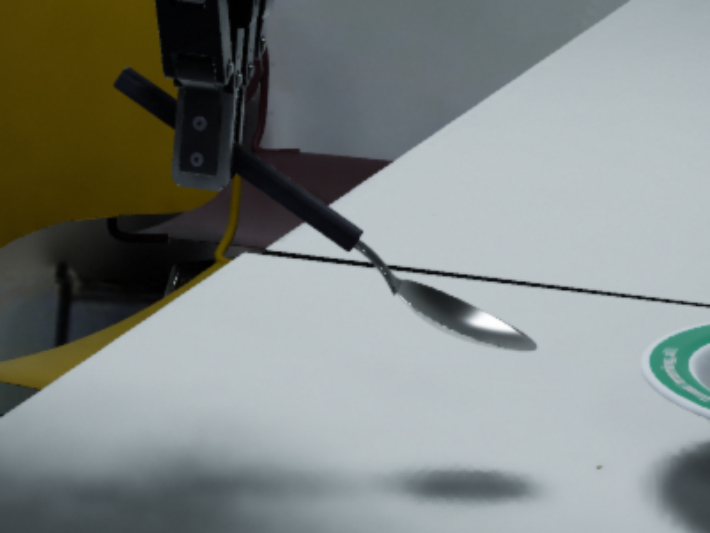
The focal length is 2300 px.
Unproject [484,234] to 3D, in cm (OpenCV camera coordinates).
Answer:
(7.2, -1.8, 127.5)

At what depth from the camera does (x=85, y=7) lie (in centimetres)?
211.0

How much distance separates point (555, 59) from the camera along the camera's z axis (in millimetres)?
1841

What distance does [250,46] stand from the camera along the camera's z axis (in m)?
0.889

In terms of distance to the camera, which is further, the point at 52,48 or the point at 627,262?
the point at 52,48

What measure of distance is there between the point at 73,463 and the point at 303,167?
1773 millimetres

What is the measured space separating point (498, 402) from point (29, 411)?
20.0 cm

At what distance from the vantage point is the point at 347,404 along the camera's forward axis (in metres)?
0.983

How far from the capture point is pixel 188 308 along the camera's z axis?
1115mm

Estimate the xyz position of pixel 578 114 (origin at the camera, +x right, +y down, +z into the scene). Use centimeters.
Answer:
(15.8, -10.8, 162.4)

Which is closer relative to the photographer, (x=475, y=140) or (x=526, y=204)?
(x=526, y=204)

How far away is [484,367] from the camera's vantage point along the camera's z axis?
1042mm

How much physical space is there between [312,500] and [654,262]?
0.412 metres

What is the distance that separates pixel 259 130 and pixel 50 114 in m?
0.683

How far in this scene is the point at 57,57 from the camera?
2.081 m

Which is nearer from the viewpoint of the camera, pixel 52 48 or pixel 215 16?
pixel 215 16

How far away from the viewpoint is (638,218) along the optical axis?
1328mm
